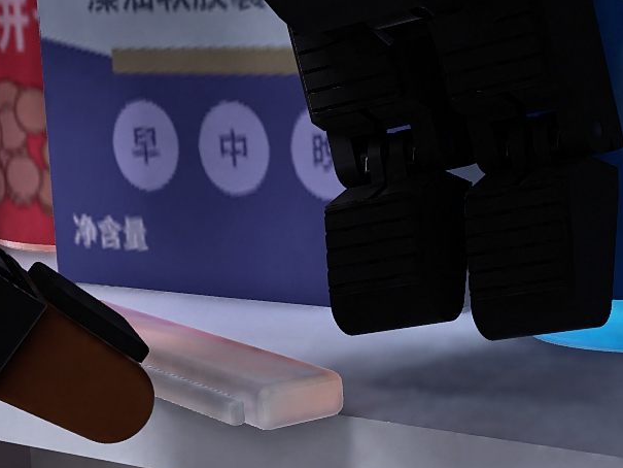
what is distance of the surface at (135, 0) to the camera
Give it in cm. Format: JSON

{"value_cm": 48.5}

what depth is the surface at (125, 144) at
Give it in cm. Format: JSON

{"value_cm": 49.5}

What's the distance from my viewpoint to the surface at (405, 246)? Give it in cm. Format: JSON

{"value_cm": 37.4}

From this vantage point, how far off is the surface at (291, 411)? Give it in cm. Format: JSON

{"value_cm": 35.8}

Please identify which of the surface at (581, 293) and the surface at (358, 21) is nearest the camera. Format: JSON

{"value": "surface at (358, 21)"}

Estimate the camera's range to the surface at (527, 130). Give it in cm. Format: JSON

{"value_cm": 37.6}

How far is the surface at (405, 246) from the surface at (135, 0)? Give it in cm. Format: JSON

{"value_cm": 14.0}

